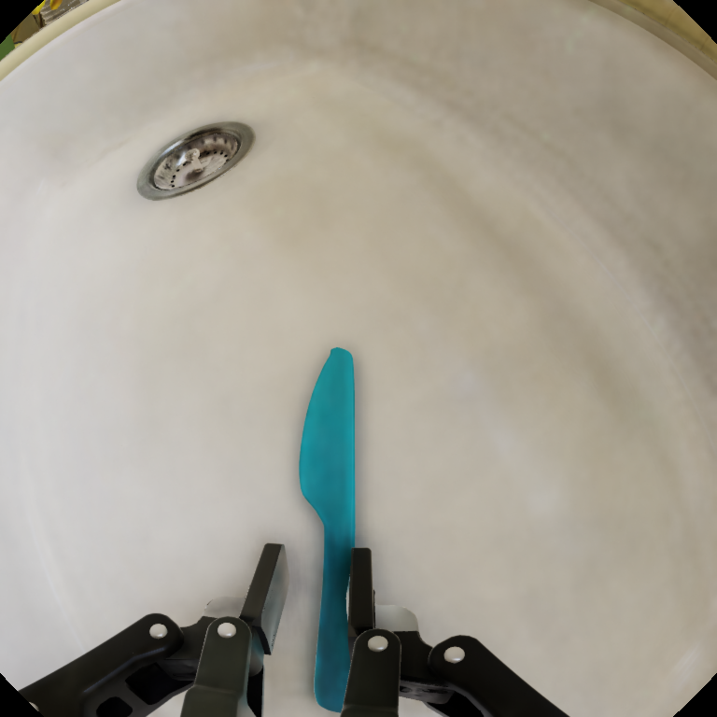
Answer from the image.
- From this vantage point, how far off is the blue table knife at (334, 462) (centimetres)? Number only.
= 12.8
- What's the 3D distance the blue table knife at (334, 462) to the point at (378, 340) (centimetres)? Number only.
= 5.9
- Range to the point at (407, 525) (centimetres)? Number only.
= 12.2
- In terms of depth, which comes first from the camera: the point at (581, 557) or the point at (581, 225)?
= point at (581, 557)
